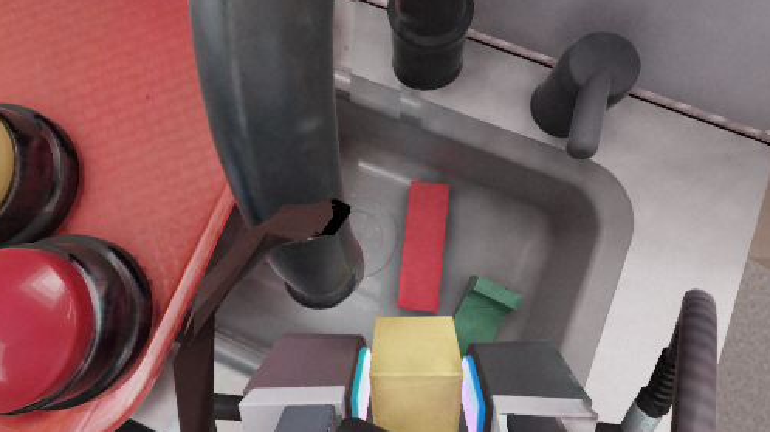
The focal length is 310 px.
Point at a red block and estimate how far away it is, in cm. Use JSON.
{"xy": [422, 234], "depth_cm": 22.1}
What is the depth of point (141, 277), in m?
0.164
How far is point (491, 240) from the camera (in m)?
0.234
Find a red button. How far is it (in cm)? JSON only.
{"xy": [14, 341], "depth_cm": 12.9}
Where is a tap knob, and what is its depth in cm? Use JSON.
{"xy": [601, 54], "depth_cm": 14.0}
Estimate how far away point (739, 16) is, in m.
0.135
